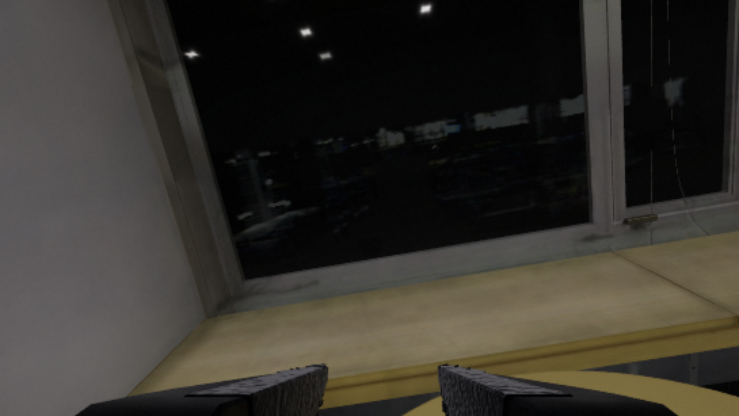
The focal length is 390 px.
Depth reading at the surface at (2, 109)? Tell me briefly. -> Roughly 96.9 cm from the viewpoint.
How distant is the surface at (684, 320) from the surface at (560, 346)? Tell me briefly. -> That's roughly 32.5 cm.
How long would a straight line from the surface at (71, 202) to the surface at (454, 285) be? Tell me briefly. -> Best guess: 122.7 cm.
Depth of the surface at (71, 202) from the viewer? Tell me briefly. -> 109.8 cm.
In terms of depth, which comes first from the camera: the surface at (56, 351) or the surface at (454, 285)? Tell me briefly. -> It looks like the surface at (56, 351) is nearer.
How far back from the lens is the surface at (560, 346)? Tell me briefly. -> The surface at (560, 346) sits about 96.8 cm away.
